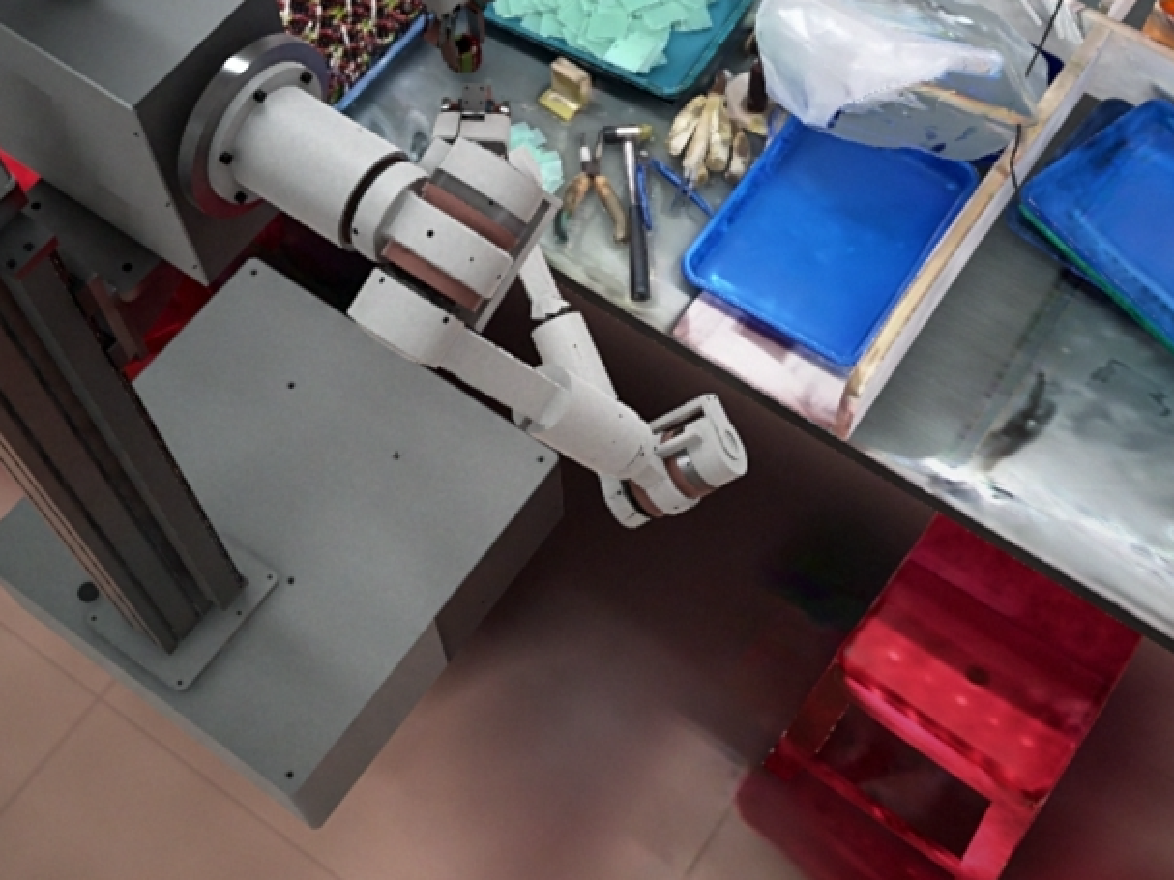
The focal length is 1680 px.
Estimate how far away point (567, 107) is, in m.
2.105
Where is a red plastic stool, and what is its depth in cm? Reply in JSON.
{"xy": [956, 648], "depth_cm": 205.0}
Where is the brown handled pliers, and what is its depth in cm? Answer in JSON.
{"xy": [557, 227], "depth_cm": 201.0}
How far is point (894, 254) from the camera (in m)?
2.011
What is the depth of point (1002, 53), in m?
1.915
